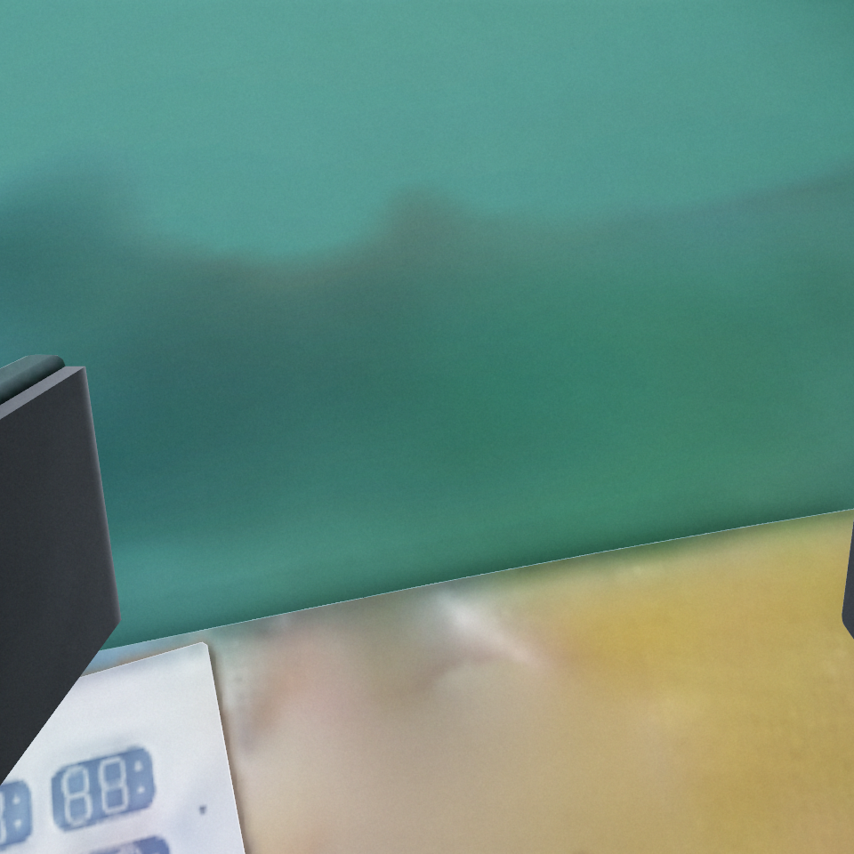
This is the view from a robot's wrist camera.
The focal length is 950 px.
pixel <615, 152> sideways correction: 2.8 centimetres to the right
pixel <197, 816> in-plane end effector correction: 4.4 centimetres to the left, 7.0 centimetres down
Own-frame vertical fingertip shift toward pixel <615, 152>: up
pixel <812, 636> horizontal side vs hand: right
pixel <812, 636> offset above or below gripper aim (wrist camera): 4.5 centimetres down
